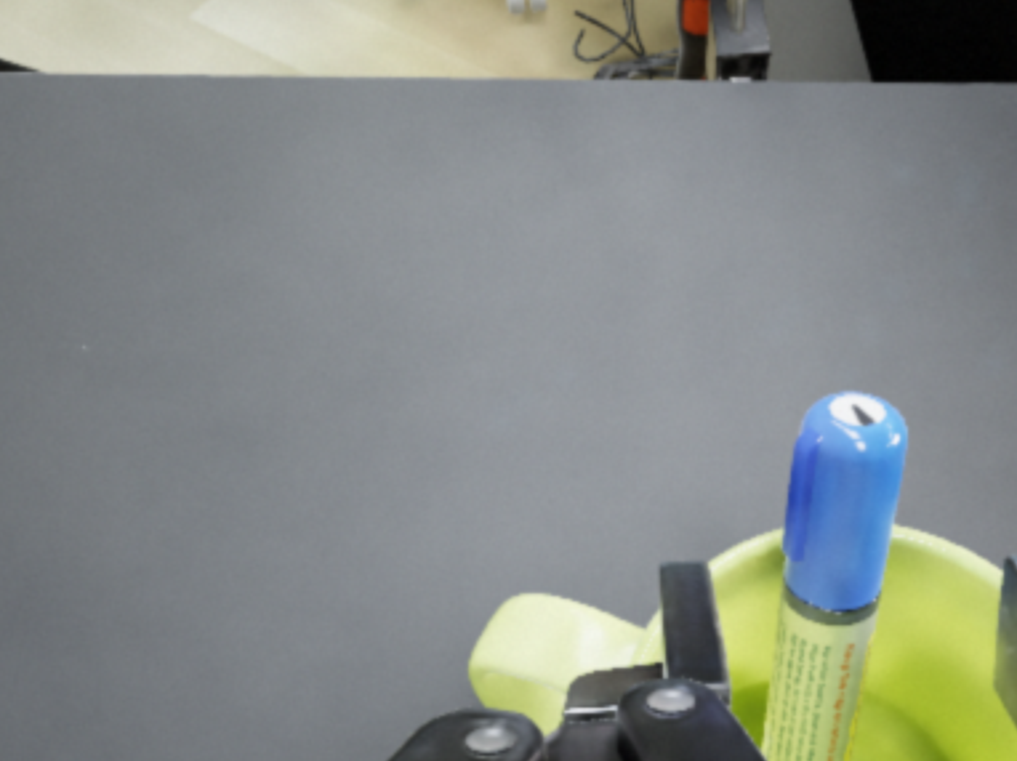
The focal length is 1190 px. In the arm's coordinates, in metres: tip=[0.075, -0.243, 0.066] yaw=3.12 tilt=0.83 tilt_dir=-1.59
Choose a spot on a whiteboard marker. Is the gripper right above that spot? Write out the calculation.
Whiteboard marker: pixel (808, 685)
Where the gripper would land: (798, 737)
Offset right in the picture ≈ 0.001 m
Offset up in the picture ≈ 0.006 m
Picture right, in the arm's axes = (cos(yaw), sin(yaw)) = (cos(3.12), sin(3.12)) = (-1.000, 0.022)
Picture up, in the arm's axes = (-sin(yaw), cos(yaw)) = (-0.022, -1.000)
Move = offset right · picture right + offset up · picture up = 0.001 · (-1.000, 0.022) + 0.006 · (-0.022, -1.000) = (-0.001, -0.006) m
Goal = tip + move = (0.075, -0.243) + (-0.001, -0.006) = (0.074, -0.249) m
Distance to move = √((-0.001)² + (-0.006)²) = 0.006 m
Lined up (within 0.02 m)? 0.006 < 0.02, so yes
